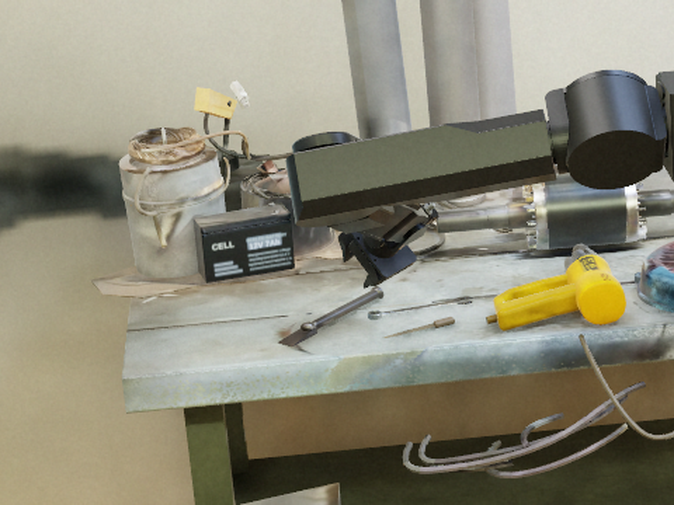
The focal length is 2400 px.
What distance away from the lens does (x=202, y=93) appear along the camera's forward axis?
401.6 cm

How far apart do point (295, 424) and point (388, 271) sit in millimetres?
1366

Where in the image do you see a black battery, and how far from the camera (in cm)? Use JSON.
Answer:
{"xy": [233, 239], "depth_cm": 388.5}

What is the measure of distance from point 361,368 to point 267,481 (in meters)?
0.978

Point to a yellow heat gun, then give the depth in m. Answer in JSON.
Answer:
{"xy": [608, 302], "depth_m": 3.569}

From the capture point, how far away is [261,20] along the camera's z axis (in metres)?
4.481

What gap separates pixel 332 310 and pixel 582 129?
2.767 ft

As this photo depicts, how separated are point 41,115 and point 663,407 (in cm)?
135.5

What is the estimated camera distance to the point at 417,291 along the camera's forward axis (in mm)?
3793

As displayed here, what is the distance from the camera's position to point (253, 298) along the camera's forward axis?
12.561ft

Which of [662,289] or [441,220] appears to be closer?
[662,289]

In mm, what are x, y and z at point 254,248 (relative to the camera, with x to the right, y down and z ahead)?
(-133, -6, 3899)

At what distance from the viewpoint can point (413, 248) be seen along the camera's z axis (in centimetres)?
398.0

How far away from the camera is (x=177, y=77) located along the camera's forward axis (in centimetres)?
451.1

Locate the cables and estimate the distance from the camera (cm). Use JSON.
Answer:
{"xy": [490, 453], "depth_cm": 359.3}

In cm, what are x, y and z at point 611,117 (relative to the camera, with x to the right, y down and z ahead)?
(34.1, -16.8, 299.1)

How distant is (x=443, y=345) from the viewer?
3.568m

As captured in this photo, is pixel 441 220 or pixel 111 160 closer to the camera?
pixel 441 220

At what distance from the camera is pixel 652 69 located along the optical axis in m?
4.544

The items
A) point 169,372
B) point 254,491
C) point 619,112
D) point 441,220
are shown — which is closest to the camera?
point 619,112
